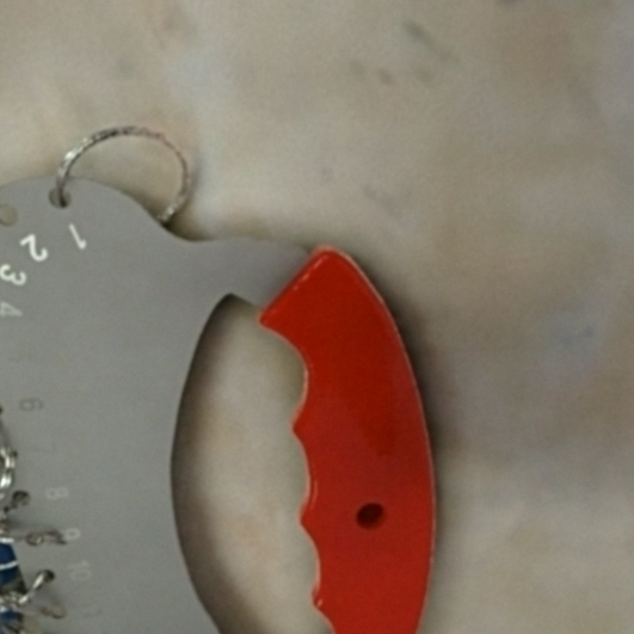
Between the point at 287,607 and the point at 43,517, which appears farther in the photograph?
the point at 287,607

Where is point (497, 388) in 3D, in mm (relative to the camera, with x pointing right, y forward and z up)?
(40, 136, -16)

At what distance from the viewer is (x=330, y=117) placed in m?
0.119

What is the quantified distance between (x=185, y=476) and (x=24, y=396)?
41 mm

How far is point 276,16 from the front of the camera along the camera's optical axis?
114mm

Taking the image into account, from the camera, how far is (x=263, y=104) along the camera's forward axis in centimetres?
11.9

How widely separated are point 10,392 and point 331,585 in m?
0.078

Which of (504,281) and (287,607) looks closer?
(504,281)

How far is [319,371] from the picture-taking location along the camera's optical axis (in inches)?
4.83

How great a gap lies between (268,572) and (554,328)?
0.091 meters

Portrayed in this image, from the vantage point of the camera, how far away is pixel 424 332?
0.434 feet

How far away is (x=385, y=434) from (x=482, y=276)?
0.125 ft

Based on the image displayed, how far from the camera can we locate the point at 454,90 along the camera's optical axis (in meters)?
0.116

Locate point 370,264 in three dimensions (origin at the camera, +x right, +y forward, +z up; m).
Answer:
(0.011, 0.128, 0.011)

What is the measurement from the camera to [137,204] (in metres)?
0.112

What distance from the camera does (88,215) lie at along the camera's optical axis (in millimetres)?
112

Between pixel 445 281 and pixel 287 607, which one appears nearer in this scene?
pixel 445 281

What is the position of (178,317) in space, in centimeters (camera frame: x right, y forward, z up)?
(-2.5, 12.0, 0.0)

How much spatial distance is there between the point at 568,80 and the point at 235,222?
0.223 ft

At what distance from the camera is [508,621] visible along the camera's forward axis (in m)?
0.157

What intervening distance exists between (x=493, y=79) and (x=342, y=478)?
8.3 centimetres
